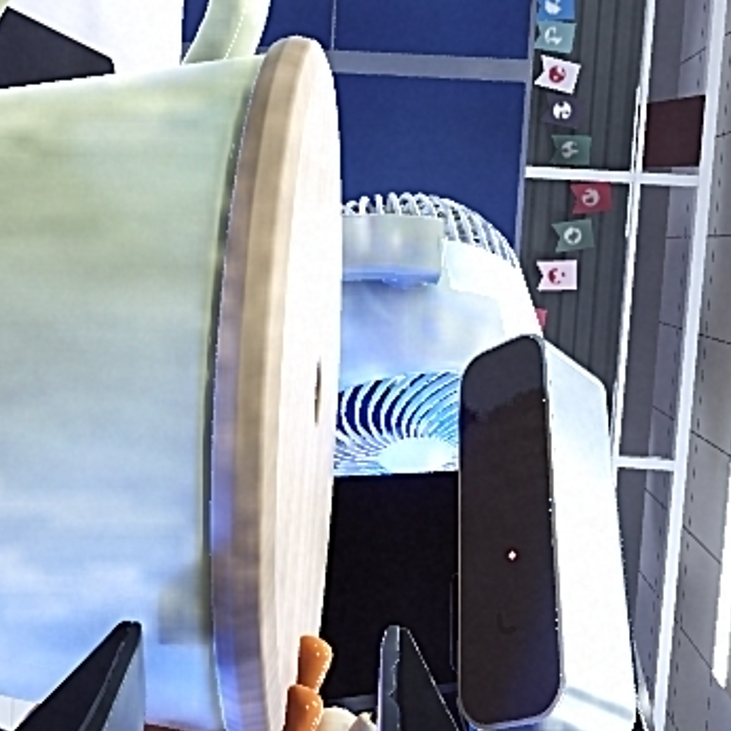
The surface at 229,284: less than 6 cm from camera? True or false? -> False.
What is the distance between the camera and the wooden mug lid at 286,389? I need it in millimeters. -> Looks like 106 mm.
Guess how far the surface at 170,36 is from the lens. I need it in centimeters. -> Estimated at 73.1 cm.
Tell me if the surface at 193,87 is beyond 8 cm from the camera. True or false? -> True.
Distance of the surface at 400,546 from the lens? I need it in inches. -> Roughly 8.3 in.
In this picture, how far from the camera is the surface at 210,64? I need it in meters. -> 0.129 m from the camera.
